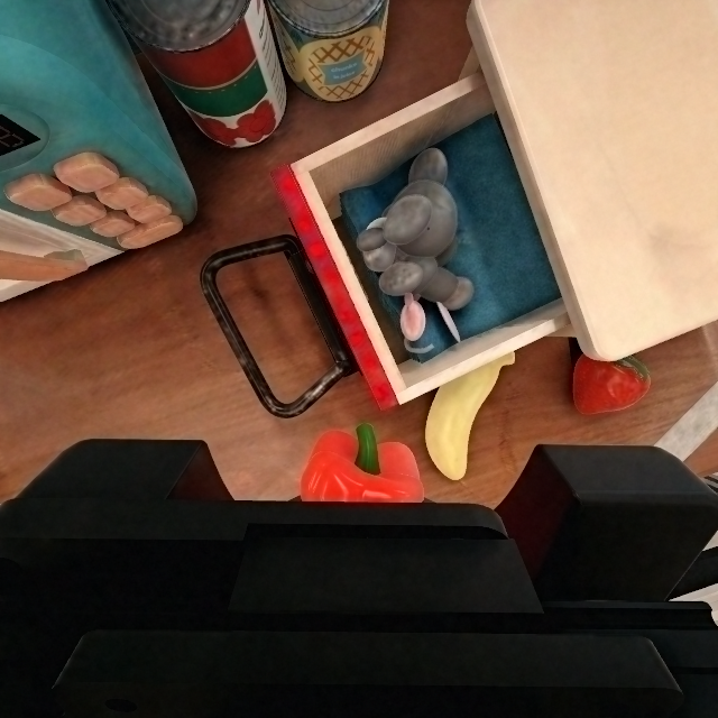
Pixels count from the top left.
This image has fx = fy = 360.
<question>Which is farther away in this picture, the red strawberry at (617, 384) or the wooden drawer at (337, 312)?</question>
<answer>red strawberry</answer>
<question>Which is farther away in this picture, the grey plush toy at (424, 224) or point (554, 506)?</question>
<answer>grey plush toy at (424, 224)</answer>
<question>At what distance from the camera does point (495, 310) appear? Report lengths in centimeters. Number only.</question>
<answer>19.5</answer>
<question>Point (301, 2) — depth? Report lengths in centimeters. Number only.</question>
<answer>18.0</answer>
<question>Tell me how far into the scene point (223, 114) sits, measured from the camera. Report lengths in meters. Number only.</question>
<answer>0.198</answer>
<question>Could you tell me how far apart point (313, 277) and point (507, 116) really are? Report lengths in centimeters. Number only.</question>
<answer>10.9</answer>
